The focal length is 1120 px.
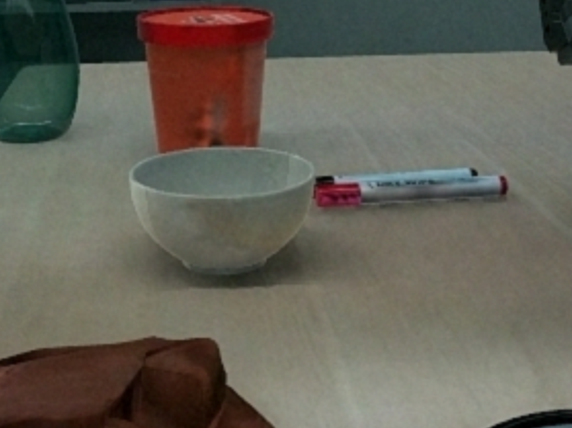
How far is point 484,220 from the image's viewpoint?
0.801 m

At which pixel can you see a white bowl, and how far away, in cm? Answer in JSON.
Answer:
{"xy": [257, 207], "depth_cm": 65.7}

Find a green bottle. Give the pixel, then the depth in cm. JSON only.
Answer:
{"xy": [11, 66], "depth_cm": 97.4}

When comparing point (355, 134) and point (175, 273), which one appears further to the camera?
point (355, 134)

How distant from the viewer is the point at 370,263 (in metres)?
0.719

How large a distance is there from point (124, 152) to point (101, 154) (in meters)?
0.020

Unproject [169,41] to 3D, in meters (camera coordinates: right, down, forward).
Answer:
(-0.094, -0.139, 0.891)

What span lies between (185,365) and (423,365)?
0.147 metres

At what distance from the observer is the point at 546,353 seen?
0.590 m

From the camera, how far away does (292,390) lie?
551 millimetres

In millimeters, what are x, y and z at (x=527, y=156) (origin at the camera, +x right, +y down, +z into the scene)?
(209, -50, 966)

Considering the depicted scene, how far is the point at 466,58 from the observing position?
142.7 cm

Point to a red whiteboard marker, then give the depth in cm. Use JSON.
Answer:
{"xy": [409, 193], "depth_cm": 83.0}

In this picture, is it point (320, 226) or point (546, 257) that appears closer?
point (546, 257)

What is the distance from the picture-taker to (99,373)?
18.61 inches

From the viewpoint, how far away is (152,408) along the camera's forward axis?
49.2cm

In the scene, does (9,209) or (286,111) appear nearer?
(9,209)

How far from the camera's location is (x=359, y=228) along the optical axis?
2.574 feet

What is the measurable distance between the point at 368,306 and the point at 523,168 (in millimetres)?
328

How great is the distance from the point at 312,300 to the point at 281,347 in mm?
68
